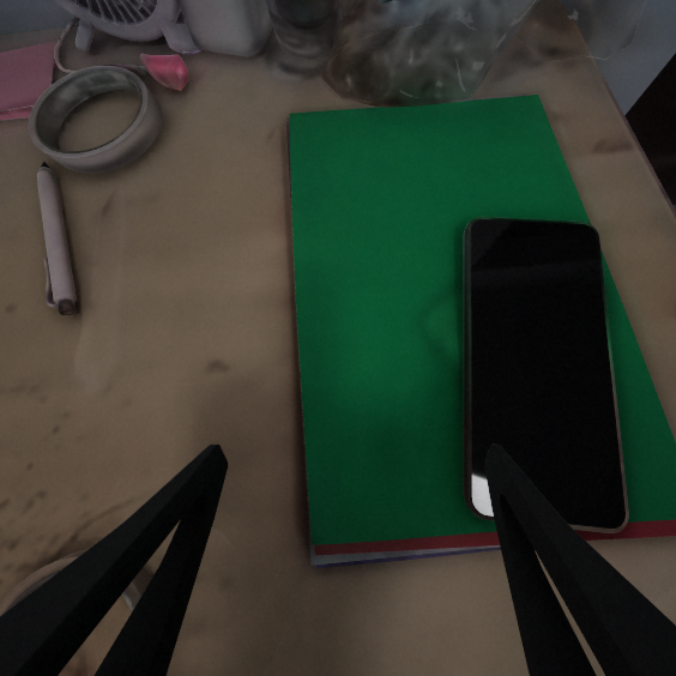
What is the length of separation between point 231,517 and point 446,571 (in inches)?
4.59

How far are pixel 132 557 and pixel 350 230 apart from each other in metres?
0.18

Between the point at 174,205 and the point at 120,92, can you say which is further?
the point at 120,92

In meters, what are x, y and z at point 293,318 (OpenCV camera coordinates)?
(-0.025, -0.017, 0.203)

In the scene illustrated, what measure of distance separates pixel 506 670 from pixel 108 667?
6.40 inches

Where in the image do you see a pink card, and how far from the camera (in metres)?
(18, 84), 0.290 metres

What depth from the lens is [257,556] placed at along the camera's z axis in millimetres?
181

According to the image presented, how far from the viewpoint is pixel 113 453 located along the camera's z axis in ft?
0.68

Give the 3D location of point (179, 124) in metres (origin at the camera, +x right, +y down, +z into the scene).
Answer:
(-0.127, -0.183, 0.256)

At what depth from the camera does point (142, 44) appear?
286 mm

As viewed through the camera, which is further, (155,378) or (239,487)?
(155,378)

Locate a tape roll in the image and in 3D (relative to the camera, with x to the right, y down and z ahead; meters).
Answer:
[44,121], at (-0.227, -0.178, 0.262)

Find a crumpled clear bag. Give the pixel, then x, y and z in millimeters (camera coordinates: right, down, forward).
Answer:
(447, 70), at (84, -201, 192)

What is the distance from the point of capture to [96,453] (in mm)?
209

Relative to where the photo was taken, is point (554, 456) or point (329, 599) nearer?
point (554, 456)

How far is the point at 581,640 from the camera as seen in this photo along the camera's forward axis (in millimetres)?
144

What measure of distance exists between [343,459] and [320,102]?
0.894 ft

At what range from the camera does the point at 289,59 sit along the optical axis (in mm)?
253

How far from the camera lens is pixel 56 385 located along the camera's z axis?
22.3 cm

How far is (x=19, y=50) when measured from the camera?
0.989ft
